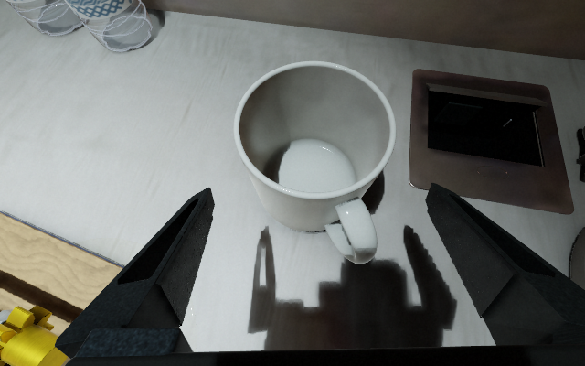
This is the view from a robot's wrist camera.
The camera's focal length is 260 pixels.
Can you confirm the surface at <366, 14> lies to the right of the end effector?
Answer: Yes
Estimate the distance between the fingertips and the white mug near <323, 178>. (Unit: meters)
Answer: 0.104
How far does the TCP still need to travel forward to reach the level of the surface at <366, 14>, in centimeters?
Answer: 23.4
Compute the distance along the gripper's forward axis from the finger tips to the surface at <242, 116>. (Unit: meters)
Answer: 0.048
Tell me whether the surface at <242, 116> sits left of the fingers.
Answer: Yes
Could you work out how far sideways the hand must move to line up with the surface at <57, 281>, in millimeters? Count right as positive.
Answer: -183
